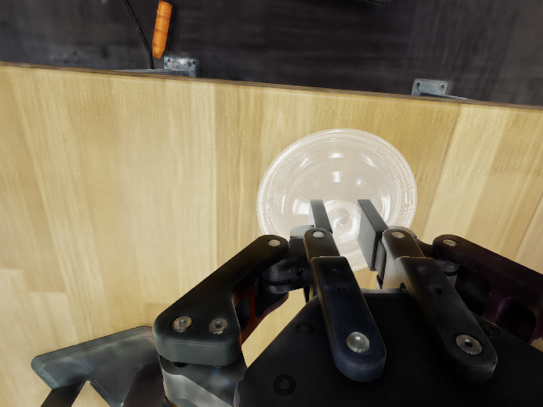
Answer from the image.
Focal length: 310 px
<question>Distance of point (254,261) from the lens?</question>
<answer>108 millimetres</answer>
<question>How much distance separates the camera from point (371,116)?</question>
<answer>167 millimetres</answer>
<question>Guess how far point (509,7) is from the lens.</question>
<answer>753 millimetres</answer>
<question>Tell me the distance from the viewpoint to point (81,240).</question>
<answer>206 millimetres</answer>
<question>What distance is point (131,97) from the camera at?</question>
<answer>167 millimetres</answer>
<question>how far away is point (218,199) from the camera in this shot</question>
<answer>191 millimetres</answer>
<question>I'd like the distance from the camera to point (372,1).</question>
<answer>705 millimetres</answer>
